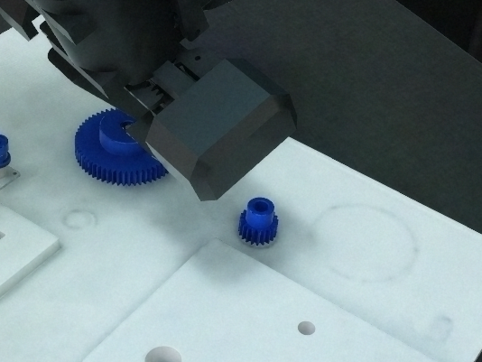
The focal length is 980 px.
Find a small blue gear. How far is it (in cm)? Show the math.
Pixel: (263, 214)
Edge pixels: (255, 243), (262, 197)
Apparent span = sqrt((262 - 255)^2 + (243 - 197)^2) = 47 px
True span ≈ 2.6 cm
Depth = focal length * true span / apparent span = 980 * 2.6 / 47 = 54.2 cm
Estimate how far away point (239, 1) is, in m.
0.754
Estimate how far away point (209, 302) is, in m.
0.498
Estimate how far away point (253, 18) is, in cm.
73.9
